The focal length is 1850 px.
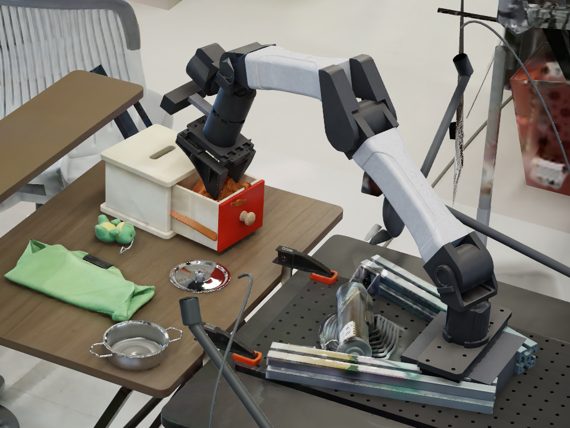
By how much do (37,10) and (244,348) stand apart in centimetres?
100.3

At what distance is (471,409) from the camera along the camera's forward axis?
2632mm

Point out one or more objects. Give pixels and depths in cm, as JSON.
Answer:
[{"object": "green cloth", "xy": [90, 276], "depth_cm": 289.8}, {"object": "wooden box", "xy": [143, 171], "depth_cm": 301.3}, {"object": "silver pot lid", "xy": [207, 273], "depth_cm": 295.3}, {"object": "silver steel pot", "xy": [133, 347], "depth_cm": 276.7}, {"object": "green doll", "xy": [124, 233], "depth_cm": 300.8}, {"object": "metallic grey cylinder", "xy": [358, 315], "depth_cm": 275.1}]

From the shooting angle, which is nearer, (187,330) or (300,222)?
(187,330)

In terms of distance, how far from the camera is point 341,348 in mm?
2693

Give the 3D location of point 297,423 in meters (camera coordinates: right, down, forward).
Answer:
(0.017, 0.296, 2.609)

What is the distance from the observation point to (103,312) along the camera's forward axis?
2.833m

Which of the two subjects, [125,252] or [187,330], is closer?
[187,330]

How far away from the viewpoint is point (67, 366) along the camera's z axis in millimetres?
2739

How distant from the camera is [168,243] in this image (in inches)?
119.55

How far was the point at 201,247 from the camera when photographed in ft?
9.941

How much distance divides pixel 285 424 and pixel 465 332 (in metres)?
0.293

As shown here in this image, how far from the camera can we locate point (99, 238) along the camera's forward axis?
3.019 metres

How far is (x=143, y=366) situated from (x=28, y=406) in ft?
3.835

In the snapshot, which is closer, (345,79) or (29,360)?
(345,79)

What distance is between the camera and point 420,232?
265.9 cm

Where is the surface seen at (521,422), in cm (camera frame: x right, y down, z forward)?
(33.6, 29.6, 261.6)

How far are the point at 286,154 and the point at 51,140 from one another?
1.846 metres
